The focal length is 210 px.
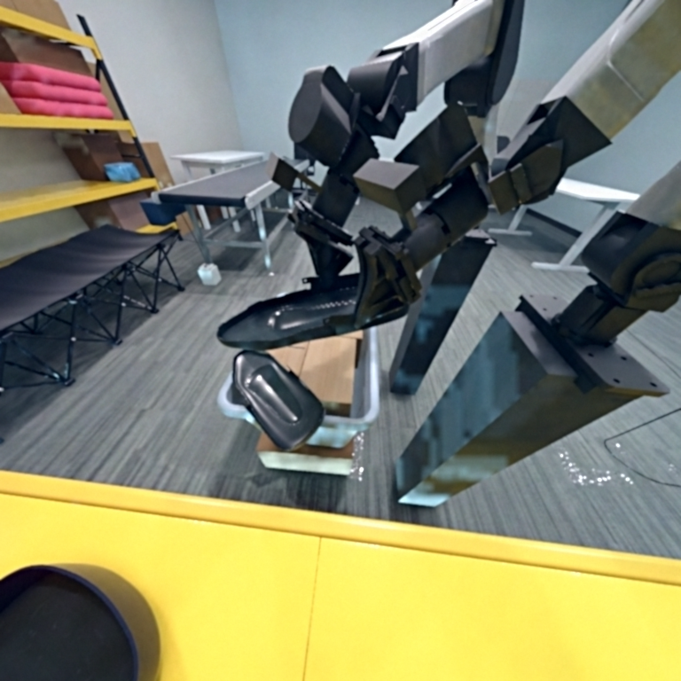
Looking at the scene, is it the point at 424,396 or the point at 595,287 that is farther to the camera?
the point at 424,396

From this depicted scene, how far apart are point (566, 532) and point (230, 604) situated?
1.24m

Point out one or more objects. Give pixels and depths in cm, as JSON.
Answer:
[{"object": "black housing", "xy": [256, 378], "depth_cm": 60.0}, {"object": "conveyor", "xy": [227, 193], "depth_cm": 155.4}, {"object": "camp bed", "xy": [33, 293], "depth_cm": 114.3}]

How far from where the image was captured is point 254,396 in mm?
563

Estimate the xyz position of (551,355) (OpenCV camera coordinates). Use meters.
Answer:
(0.297, 0.021, 0.302)

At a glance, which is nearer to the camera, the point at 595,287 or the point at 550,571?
the point at 550,571

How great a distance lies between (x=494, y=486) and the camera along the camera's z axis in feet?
2.96

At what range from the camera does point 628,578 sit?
19.6 centimetres

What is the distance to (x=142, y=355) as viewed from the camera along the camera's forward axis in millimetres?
1327

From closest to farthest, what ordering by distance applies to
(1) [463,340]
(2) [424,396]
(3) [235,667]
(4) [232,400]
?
(3) [235,667] < (4) [232,400] < (2) [424,396] < (1) [463,340]

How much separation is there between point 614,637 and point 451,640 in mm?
130

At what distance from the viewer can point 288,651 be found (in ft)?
0.52

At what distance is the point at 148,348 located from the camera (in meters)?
1.37

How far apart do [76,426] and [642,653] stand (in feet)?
5.57

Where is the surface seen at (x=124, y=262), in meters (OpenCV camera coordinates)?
(-1.356, -0.493, 1.346)

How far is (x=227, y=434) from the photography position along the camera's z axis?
1.01 meters

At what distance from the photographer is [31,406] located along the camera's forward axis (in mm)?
1062

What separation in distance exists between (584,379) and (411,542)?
0.29 metres
